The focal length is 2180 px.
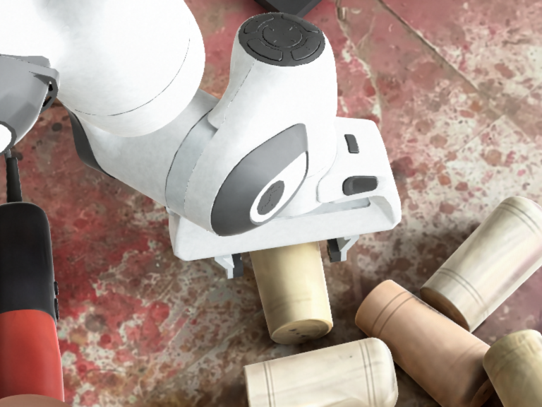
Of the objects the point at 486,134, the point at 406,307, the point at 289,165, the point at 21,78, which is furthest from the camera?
the point at 486,134

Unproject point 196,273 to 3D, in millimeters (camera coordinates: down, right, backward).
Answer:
(63, -67, -1973)

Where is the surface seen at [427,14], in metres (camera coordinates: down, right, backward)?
(-0.183, 0.151, -2.109)

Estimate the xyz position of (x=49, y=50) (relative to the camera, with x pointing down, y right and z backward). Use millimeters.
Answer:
(-97, -141, -1385)

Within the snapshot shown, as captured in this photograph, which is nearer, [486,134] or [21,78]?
[21,78]

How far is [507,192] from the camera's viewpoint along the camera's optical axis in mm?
2016

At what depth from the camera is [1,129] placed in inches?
53.05

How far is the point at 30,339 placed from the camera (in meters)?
1.87

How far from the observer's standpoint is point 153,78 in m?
1.45

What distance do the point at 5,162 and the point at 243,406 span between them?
13.03 inches

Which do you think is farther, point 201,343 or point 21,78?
point 201,343

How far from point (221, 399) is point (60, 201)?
0.25m

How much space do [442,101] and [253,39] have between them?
1.299ft

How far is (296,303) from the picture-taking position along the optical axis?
74.70 inches

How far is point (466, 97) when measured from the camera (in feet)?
6.77

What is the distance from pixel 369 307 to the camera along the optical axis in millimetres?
1907

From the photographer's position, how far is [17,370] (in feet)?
6.07

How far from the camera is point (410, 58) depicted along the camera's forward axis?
2085mm

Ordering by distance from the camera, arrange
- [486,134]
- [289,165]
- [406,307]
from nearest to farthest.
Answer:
[289,165] → [406,307] → [486,134]

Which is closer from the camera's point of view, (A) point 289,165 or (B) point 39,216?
(A) point 289,165

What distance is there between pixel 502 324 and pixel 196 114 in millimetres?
404

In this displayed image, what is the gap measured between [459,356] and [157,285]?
28.9cm

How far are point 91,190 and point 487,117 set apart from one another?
379 mm
